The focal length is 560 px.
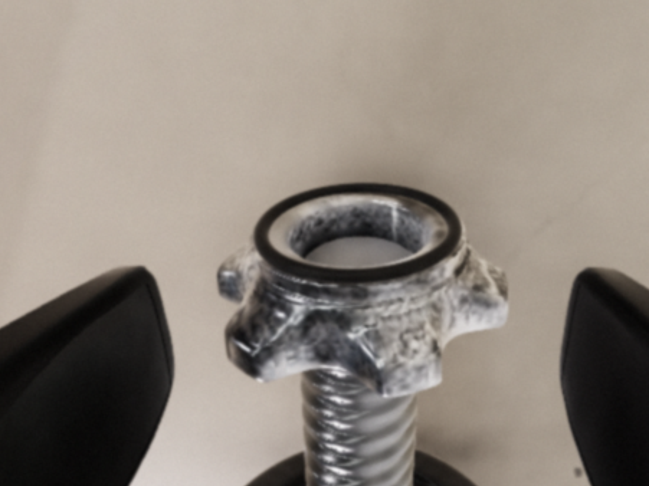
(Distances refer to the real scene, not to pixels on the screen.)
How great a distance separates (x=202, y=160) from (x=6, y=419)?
0.311ft

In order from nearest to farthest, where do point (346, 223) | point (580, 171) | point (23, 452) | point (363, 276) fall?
1. point (23, 452)
2. point (363, 276)
3. point (346, 223)
4. point (580, 171)

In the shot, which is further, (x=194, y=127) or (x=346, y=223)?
(x=194, y=127)

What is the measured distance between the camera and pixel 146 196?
0.15m

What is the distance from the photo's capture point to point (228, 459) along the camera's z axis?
203mm

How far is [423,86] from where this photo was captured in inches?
5.12

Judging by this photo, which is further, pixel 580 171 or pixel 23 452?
pixel 580 171

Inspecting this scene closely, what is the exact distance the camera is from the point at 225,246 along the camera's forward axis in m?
0.16

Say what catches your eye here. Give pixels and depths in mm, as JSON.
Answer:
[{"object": "silver star nut", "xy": [420, 294], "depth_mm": 87}]

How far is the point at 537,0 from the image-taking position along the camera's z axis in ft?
0.38

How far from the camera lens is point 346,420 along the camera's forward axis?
107 millimetres

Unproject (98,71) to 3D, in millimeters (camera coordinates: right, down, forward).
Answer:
(-52, -42, 138)

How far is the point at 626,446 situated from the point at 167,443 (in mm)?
168

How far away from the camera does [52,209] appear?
0.16m

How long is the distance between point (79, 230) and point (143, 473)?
97mm

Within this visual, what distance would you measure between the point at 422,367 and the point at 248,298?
0.101 feet

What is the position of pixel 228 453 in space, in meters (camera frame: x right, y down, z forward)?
(-0.031, 0.071, 0.202)

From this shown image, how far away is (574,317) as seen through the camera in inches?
3.14
